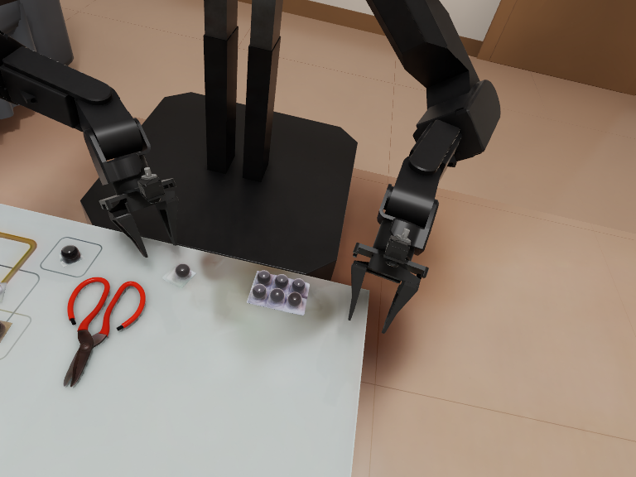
> Of the surface at 375,456 and the surface at 30,440, which lies nearer to the camera?
Closer: the surface at 30,440
> Estimate how far from the lens the red handled scissors at 84,352 is.
The depth is 600 mm.
> Quick check: how far is the surface at 375,456 from the red handled scissors at 84,352?
674 mm or so.
> Give me the range from the camera to the surface at 539,348.
1253 mm.
> How much extra depth does the surface at 564,156 have over the surface at 571,444?
Estimated 903 mm.
> depth of the surface at 2,449
It's about 517 mm away.
> Estimate the true distance between the surface at 2,449 and the surface at 30,440.
roughly 28 mm
> From this vantage point, how far off is the surface at 631,273?
That's 1526 mm.
